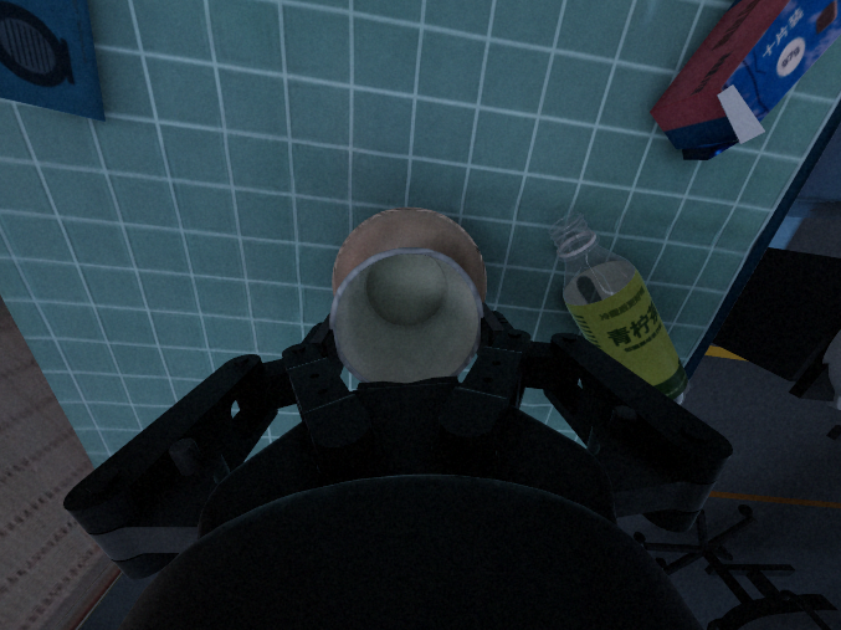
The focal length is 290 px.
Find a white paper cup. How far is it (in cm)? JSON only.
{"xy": [390, 291], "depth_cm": 20.3}
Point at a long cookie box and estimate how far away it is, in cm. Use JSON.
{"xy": [816, 6], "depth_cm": 16.3}
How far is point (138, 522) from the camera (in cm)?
6.1
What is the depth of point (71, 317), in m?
0.279
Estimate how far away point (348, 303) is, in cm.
14.9
